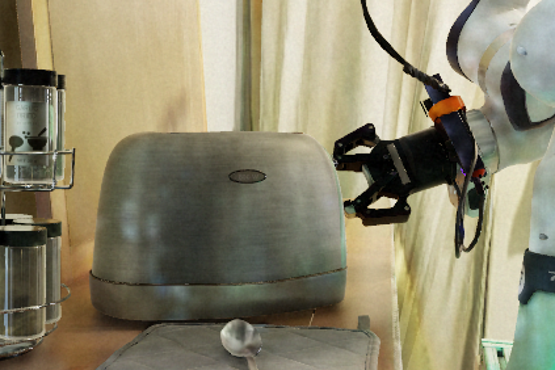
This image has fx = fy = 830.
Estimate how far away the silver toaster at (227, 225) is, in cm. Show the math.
Real span ≈ 26.1 cm
Edges: (95, 225), (344, 225)
Span in pixels = 344 - 95 = 249 px
Depth = focal length * real span / span in pixels = 830 * 26.1 / 249 = 87.0 cm
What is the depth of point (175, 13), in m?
1.594
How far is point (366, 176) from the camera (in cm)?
108.3
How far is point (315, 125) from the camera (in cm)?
278.0
